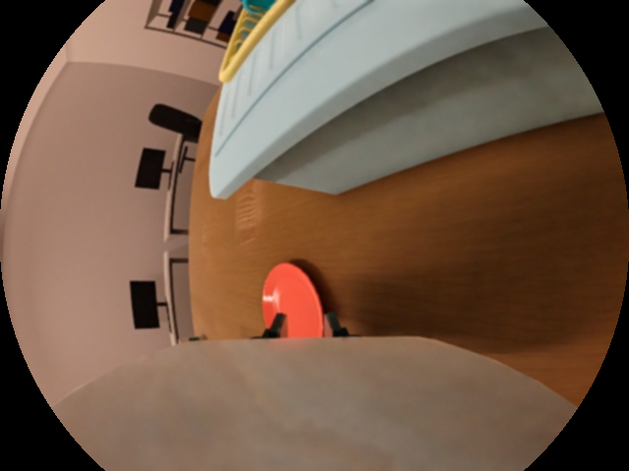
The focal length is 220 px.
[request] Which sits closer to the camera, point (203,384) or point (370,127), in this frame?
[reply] point (203,384)
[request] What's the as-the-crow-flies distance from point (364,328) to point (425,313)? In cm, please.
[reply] 5.0 centimeters
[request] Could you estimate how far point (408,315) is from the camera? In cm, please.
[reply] 12.3 centimeters
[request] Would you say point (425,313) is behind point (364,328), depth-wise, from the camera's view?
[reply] no
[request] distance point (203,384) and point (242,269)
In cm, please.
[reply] 28.9 centimeters
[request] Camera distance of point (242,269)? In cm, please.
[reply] 30.8 centimeters
